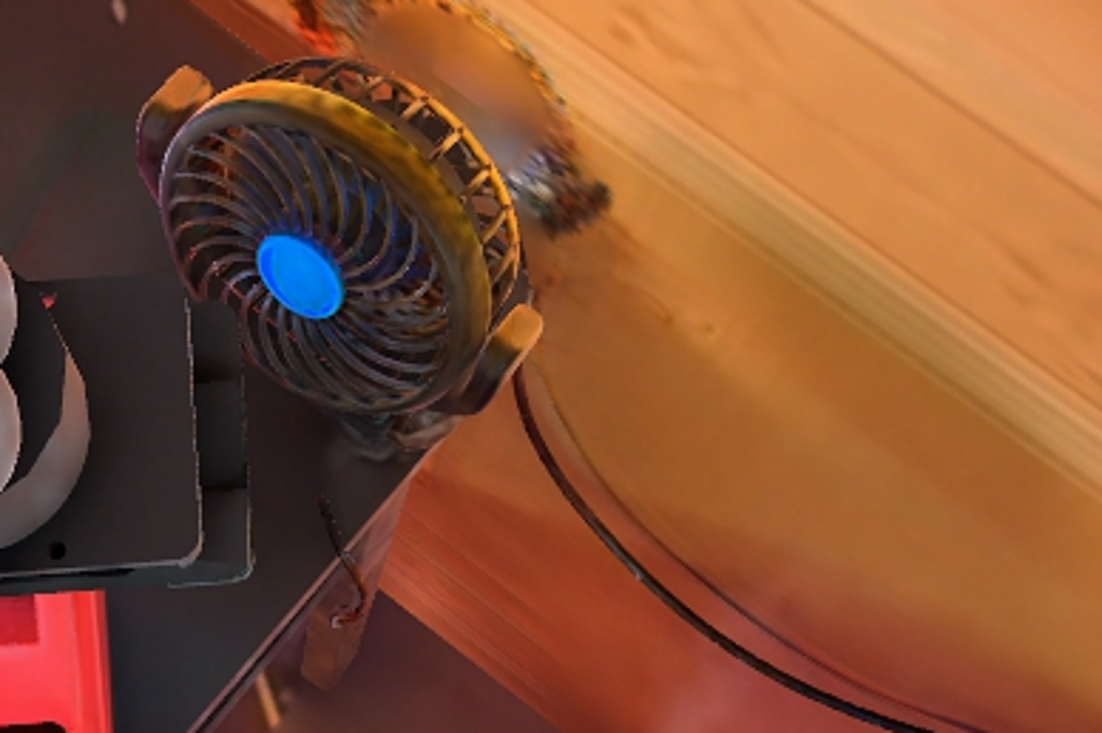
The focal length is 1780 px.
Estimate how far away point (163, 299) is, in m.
0.398
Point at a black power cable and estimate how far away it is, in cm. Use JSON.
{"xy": [577, 504], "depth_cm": 79.3}
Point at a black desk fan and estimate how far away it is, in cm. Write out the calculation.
Pixel: (373, 240)
Edges: (227, 91), (491, 401)
Apparent size = sqrt((491 - 227)^2 + (401 - 91)^2) = 407 px
Real size ≈ 11.5 cm
Depth = focal length * real size / apparent size = 1780 * 11.5 / 407 = 50.3 cm
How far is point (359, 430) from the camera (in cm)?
58.9
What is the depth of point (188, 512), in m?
0.387
